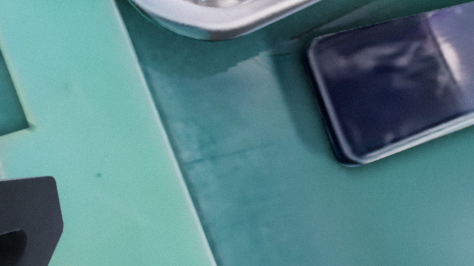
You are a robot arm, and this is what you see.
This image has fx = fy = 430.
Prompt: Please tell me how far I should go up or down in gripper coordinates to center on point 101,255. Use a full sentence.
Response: The TCP, moving up or down in the tool frame to center on point 101,255, needs to go 2.3 in down.

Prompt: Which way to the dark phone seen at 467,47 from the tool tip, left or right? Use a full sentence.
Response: With respect to the fingers, the dark phone is located on the right.

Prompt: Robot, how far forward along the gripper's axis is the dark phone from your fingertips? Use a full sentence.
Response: Along the tool axis, the dark phone sits beyond the tool tip by 6.8 in.

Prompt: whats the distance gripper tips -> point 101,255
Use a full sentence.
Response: The gap between the jaw tips and point 101,255 is about 4.4 in.

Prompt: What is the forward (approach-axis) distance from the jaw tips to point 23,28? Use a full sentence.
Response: The forward distance from the fingertips along the gripper's pointing direction to point 23,28 is 3.9 in.

